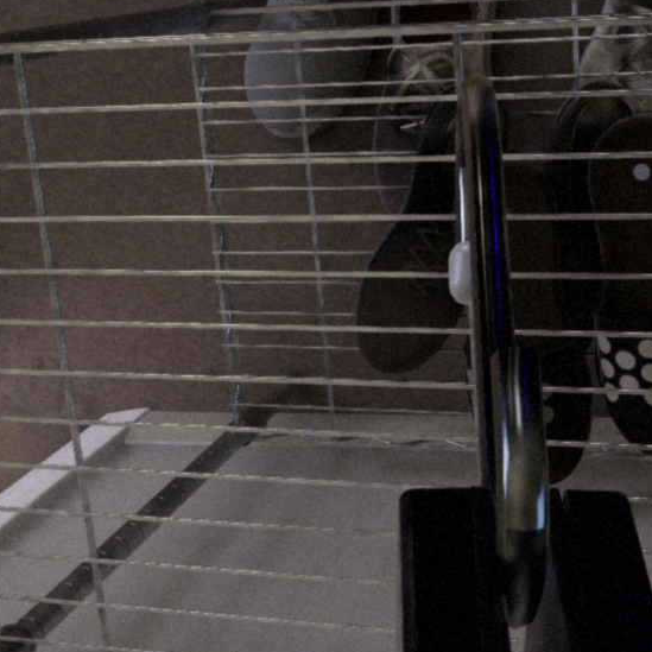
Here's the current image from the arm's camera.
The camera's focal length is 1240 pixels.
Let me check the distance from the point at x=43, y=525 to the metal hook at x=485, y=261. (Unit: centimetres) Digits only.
110.8
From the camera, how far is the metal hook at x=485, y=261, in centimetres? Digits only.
11.6
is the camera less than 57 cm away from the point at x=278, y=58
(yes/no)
No
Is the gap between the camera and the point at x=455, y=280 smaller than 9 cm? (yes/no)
No
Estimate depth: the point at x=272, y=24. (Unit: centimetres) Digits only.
115.9
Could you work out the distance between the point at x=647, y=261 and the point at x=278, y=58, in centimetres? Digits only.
41.6
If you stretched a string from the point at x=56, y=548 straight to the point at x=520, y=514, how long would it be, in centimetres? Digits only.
108.1
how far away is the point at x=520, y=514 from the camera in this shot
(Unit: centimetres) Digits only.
8.7
